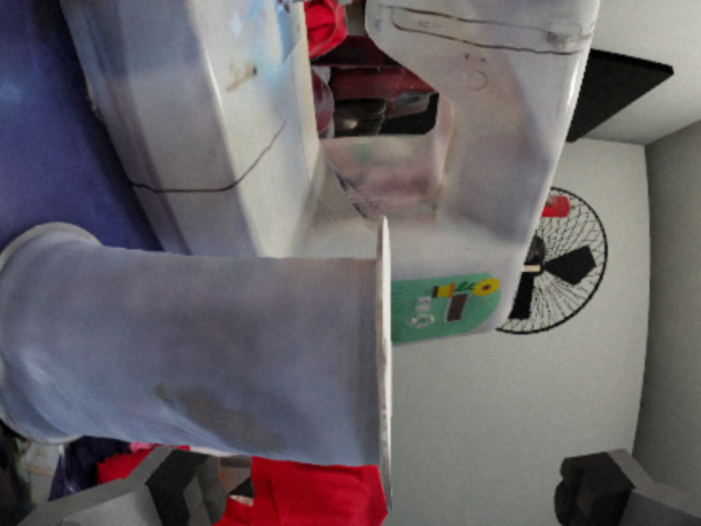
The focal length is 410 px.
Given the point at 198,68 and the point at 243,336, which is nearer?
the point at 243,336

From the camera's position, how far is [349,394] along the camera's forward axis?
12.2 cm

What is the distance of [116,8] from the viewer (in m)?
0.148

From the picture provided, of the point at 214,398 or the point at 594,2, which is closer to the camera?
the point at 214,398

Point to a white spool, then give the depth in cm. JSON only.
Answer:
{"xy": [314, 370], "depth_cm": 12.4}

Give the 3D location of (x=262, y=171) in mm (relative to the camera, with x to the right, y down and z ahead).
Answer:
(-57, -59, 257)

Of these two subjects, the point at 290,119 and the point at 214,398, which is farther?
the point at 290,119

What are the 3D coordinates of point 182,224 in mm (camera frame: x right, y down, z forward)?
(-113, -25, 258)

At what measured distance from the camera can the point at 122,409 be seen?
13.4cm

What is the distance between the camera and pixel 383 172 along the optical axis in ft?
1.245

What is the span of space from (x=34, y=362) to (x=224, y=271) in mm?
95

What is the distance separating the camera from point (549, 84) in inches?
7.96

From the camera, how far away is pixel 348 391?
0.122m

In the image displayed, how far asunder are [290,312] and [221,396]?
3.7 centimetres

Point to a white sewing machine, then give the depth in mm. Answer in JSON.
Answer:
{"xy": [148, 34], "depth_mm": 160}

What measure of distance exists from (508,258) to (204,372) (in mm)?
268

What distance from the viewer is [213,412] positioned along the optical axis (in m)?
0.129

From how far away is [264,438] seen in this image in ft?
0.429

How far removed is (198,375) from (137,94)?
0.154m
